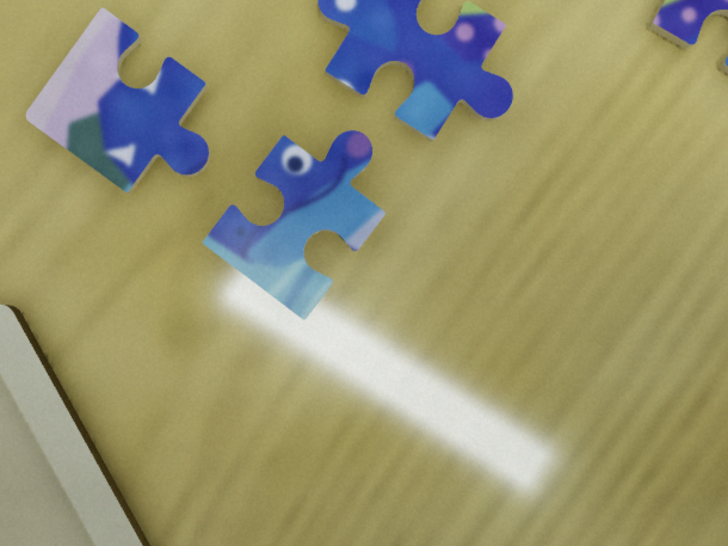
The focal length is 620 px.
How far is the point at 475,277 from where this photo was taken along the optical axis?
0.458 ft

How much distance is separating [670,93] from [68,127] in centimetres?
13.1

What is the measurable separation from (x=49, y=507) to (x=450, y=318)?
0.097 m

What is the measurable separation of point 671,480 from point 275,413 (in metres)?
0.089

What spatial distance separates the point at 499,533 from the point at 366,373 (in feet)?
0.151

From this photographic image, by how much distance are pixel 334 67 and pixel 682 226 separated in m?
0.084

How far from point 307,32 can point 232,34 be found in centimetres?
1.7

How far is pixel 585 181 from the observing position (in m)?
0.144

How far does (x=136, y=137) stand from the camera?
133 millimetres

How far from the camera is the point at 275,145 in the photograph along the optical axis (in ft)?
0.455

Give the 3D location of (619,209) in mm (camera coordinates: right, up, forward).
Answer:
(56, 13, 144)

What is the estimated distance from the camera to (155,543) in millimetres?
128

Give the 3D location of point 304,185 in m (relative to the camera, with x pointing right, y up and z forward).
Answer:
(-0.013, 0.018, 0.136)

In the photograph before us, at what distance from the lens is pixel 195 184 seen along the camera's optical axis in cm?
13.6

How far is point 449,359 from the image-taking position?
0.138 meters

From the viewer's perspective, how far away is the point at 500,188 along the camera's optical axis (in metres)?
0.142

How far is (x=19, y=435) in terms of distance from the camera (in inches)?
4.95

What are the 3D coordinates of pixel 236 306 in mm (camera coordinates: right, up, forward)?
(-28, -8, 135)
